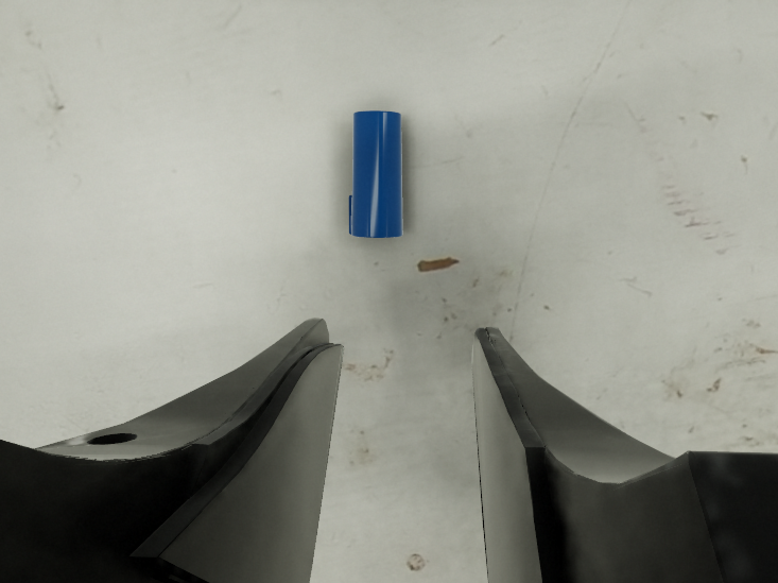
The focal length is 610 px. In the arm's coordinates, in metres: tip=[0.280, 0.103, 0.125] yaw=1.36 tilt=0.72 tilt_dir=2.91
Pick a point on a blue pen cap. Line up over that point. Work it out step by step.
Blue pen cap: at (380, 164)
Where the gripper would land: (407, 277)
Error right in the image ≈ -0.008 m
Error up in the image ≈ 0.035 m
Image right, in the arm's axes = (cos(yaw), sin(yaw)) = (cos(1.36), sin(1.36)) = (0.209, 0.978)
Image up, in the arm's axes = (-sin(yaw), cos(yaw)) = (-0.978, 0.209)
Move = error right * image right + error up * image up = -0.008 * (0.209, 0.978) + 0.035 * (-0.978, 0.209) = (-0.036, -0.001) m
Target = tip + move = (0.280, 0.103) + (-0.036, -0.001) = (0.244, 0.102) m
Distance to move = sqrt((-0.036)^2 + (-0.001)^2) = 0.036 m
Lined up before the move (within 0.02 m)? 0.036 >= 0.02, so no
